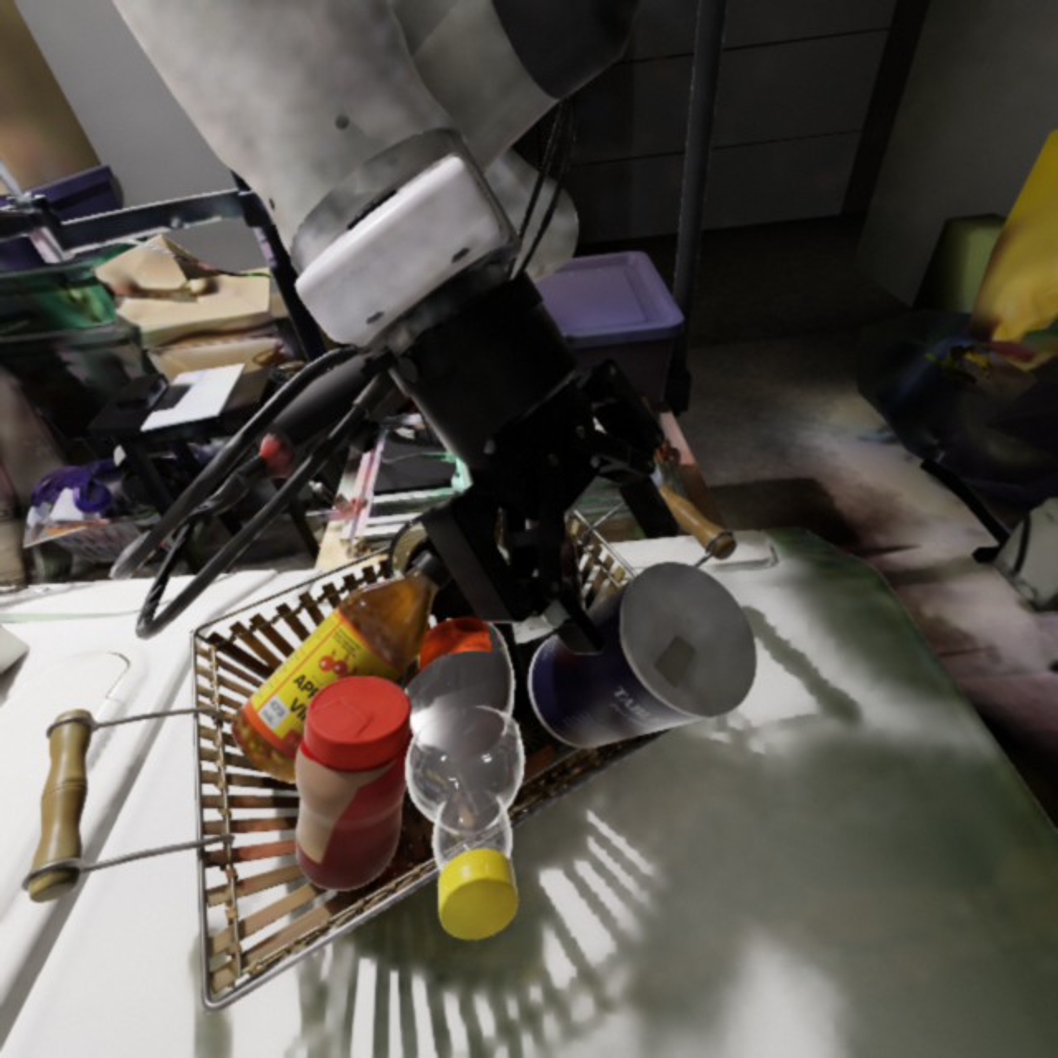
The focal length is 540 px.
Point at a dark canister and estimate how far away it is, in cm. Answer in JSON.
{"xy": [643, 671], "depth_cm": 26.8}
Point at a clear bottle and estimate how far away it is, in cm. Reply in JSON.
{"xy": [462, 802], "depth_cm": 26.9}
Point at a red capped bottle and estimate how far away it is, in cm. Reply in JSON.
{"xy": [331, 817], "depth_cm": 31.0}
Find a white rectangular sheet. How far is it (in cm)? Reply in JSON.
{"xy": [179, 400], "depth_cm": 145.9}
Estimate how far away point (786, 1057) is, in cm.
29.4
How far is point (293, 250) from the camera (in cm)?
20.7
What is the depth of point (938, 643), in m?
1.459
